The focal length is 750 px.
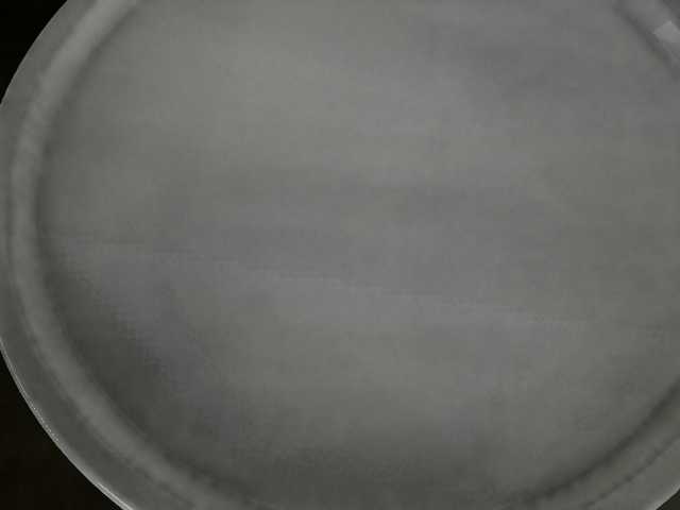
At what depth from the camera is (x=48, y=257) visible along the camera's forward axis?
0.085 metres

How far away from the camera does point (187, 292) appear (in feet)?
0.272

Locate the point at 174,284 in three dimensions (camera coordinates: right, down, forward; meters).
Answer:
(-0.018, 0.003, 0.083)

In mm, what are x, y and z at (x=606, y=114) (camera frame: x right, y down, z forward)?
(33, -17, 92)

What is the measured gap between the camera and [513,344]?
0.265 ft

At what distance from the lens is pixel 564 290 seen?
0.273ft

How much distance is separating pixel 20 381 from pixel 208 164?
0.032 metres

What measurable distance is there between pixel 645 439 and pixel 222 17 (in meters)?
0.071

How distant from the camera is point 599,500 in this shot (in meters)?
0.072

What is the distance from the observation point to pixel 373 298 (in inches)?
3.26

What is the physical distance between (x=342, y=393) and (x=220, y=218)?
0.025 metres

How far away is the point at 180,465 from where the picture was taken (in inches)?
2.98

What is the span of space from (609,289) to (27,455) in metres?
0.132

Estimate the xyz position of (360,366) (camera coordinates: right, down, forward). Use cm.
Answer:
(0.2, 1.2, 8.0)

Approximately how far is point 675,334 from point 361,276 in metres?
0.034

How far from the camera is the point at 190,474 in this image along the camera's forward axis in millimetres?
75

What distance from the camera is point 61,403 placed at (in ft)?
0.247

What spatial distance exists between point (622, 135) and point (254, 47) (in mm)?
47
